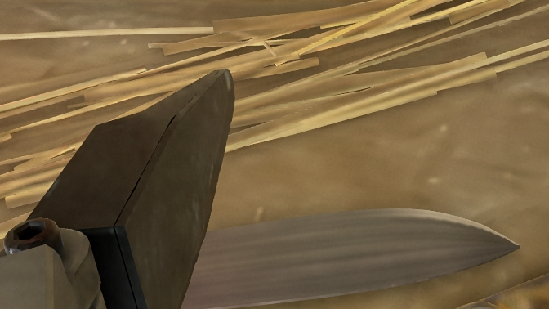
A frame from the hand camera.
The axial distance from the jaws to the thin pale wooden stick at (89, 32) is 0.125 m.
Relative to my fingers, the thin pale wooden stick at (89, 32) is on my left.
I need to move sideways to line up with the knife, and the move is 0.009 m left.
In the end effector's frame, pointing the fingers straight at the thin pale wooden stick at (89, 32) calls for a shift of 0.116 m left and 0.042 m down.
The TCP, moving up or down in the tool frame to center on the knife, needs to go 0.084 m down.
